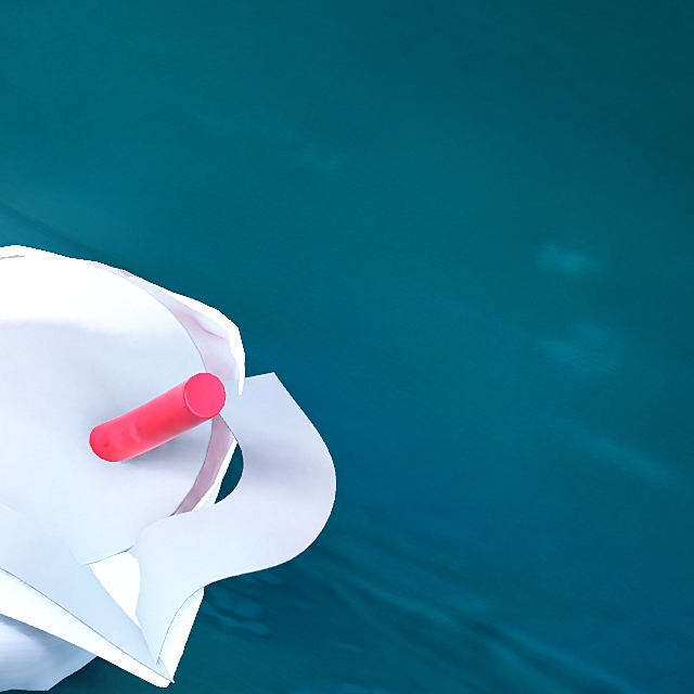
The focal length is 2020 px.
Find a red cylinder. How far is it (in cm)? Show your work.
Pixel: (209, 396)
Edge pixels: (149, 401), (169, 440)
Size in the image = sqrt((169 - 149)**2 + (440 - 401)**2) = 44 px
Actual size ~ 1.1 cm
Distance from the camera = focal length * actual size / size in the image = 2020 * 1.1 / 44 = 50.5 cm
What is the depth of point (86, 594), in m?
0.54
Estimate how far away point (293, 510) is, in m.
0.55
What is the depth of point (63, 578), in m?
0.54
